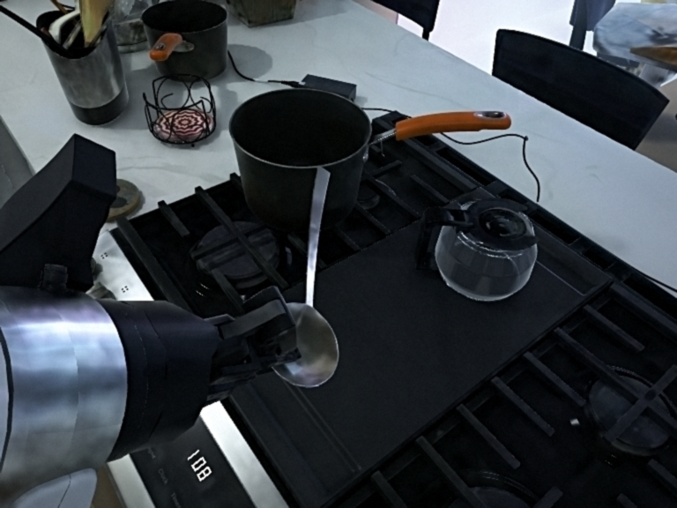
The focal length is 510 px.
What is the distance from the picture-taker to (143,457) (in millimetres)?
544

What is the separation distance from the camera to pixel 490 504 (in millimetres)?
512

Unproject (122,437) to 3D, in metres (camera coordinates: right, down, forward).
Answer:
(-0.090, 0.076, 0.214)

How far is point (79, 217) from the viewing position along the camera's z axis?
0.229 metres

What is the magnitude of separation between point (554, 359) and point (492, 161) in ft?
1.324

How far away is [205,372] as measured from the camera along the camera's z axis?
25.3 centimetres

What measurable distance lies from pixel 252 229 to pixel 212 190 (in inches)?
4.92

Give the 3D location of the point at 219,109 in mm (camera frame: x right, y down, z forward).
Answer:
(-234, -283, 1009)

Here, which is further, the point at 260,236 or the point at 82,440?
the point at 260,236

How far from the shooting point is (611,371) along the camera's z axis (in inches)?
23.45

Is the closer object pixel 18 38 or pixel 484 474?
pixel 484 474

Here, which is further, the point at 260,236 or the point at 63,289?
the point at 260,236

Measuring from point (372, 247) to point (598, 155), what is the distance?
1.742 ft

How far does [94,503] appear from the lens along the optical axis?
1.348 m

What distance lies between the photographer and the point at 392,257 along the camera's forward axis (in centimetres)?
70.9

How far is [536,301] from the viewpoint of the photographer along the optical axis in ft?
2.185

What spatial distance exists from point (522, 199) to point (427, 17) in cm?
94.5
